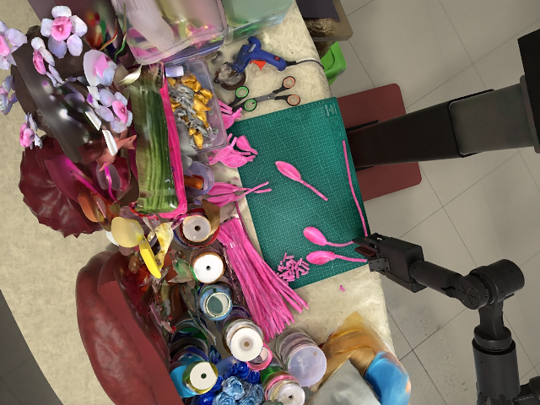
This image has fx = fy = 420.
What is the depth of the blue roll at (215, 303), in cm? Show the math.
Actual size ≈ 7.7 cm
Edge pixels: (201, 289), (227, 315)
Apparent size = √((227 − 201)² + (315 − 289)²) = 37 px
Depth = focal length × actual size ÷ apparent size = 420 × 7.7 ÷ 37 = 87.4 cm
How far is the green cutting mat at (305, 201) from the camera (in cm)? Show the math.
Actual size ≈ 44.8 cm
Edge pixels: (280, 110), (327, 277)
Apparent size = √((327 − 280)² + (277 − 110)²) = 173 px
Depth = focal length × actual size ÷ apparent size = 420 × 44.8 ÷ 173 = 108.8 cm
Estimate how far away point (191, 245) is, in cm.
88.8
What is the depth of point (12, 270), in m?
0.965
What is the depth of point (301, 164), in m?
1.088
